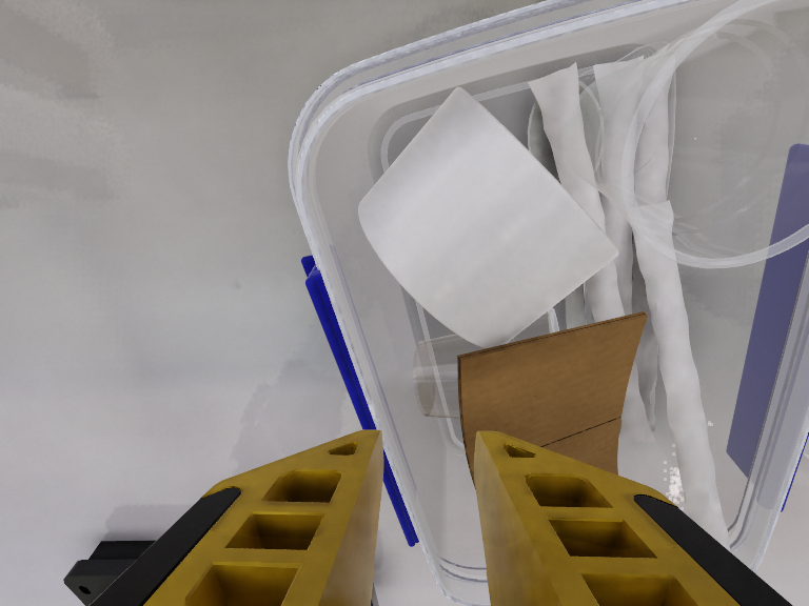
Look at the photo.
- Lateral offset, tool tip to the white roll seen at (458, 262) in centimetres?
- 0.6 cm right, more or less.
- The white wrapped straw seen at (675, 322) is the target. How far do I shift sideways and vertically to align in centimetres?
- Needs 8.3 cm right and 1.0 cm up to point at the white wrapped straw seen at (675, 322).
- what move, relative to the hand itself, reaches point (400, 79)
Use centimetres.
- The move is 0.7 cm left, 7.9 cm up and 1.0 cm forward.
- Figure out the distance from the fingertips to point (247, 309). Use centimetres.
- 11.8 cm away.
- does point (83, 401) fall within 40 cm of gripper tips
- Yes.
